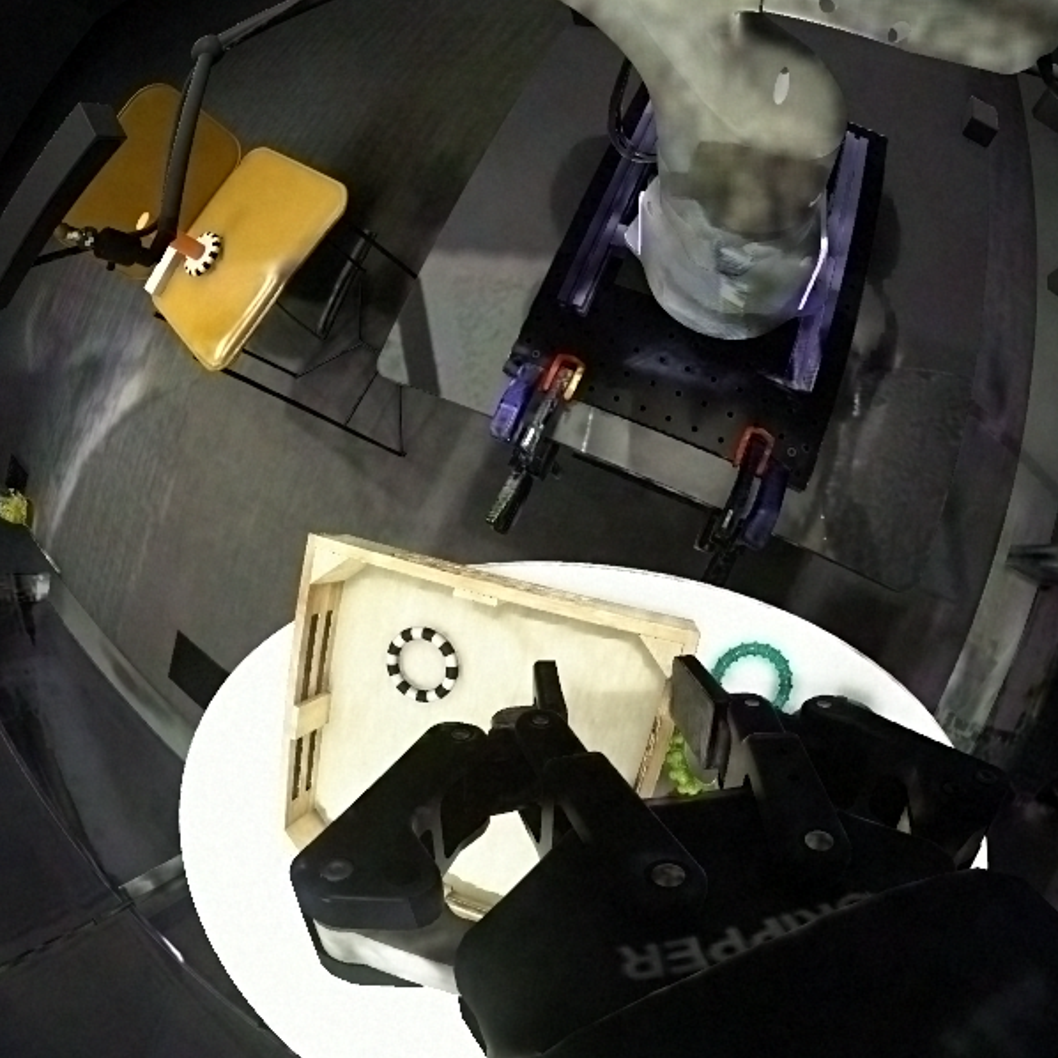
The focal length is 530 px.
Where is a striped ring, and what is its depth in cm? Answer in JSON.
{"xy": [430, 634], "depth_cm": 38.8}
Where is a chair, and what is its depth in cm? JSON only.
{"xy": [246, 273], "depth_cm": 87.3}
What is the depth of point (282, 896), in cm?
43.4
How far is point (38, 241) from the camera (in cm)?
21.2
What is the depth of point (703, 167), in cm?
22.6
